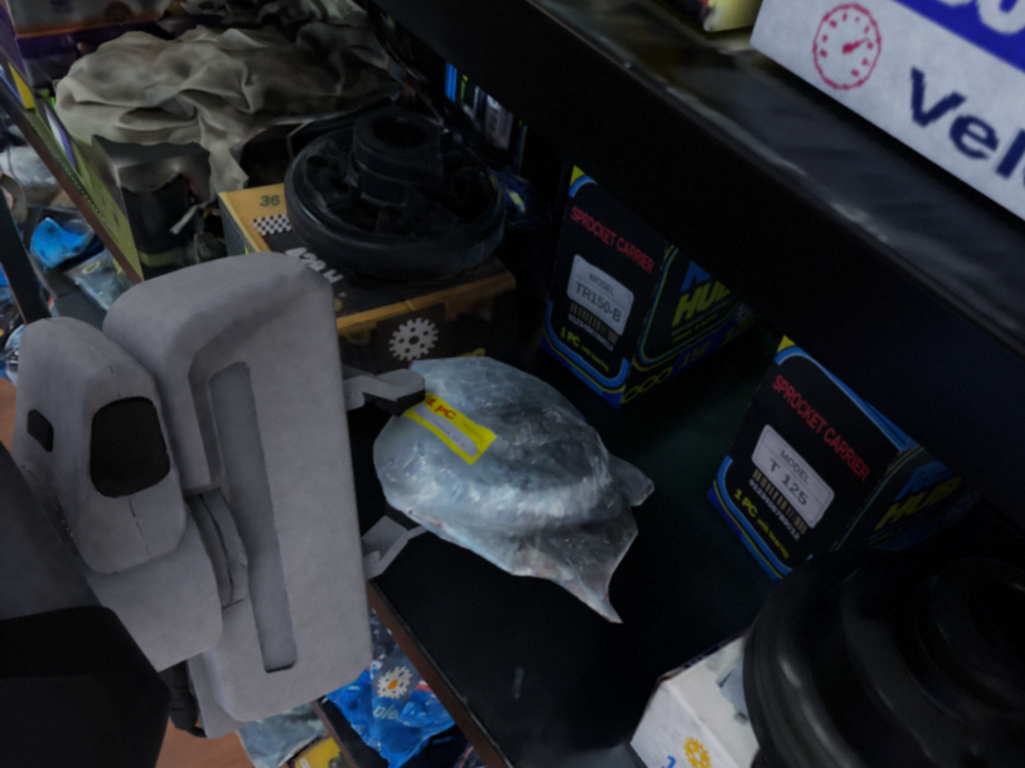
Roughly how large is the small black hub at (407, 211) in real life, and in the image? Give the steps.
Physical size ≈ 12.4 cm
Opposite edges: (310, 141), (478, 263)
Apparent size = sqrt((478 - 310)^2 + (263 - 141)^2) = 208 px
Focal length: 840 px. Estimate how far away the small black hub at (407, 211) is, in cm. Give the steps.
Depth = focal length * physical size / apparent size = 840 * 12.4 / 208 = 50.1 cm
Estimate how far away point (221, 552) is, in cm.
31.0
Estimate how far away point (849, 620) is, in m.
0.30
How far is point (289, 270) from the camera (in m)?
0.30
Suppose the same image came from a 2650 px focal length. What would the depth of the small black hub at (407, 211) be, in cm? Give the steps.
Depth = focal length * physical size / apparent size = 2650 * 12.4 / 208 = 158.0 cm
